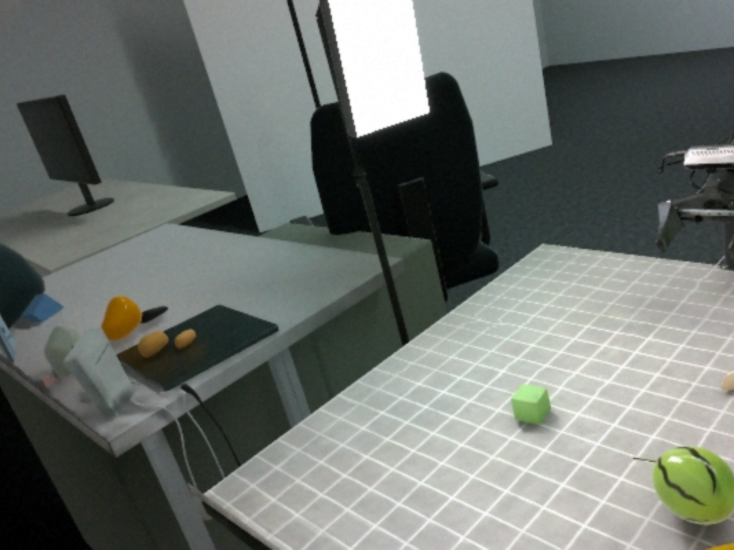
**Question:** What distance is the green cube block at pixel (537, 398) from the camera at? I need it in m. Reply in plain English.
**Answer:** Looks like 0.808 metres.

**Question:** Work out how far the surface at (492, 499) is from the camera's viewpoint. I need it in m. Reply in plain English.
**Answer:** The surface at (492, 499) sits about 0.720 metres away.

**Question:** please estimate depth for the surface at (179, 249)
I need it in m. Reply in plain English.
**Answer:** I'd say 1.988 metres.

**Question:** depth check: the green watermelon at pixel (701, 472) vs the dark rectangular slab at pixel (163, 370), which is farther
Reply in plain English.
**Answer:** It would be the dark rectangular slab.

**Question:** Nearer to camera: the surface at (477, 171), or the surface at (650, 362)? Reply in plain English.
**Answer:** The nearer one is the surface at (650, 362).

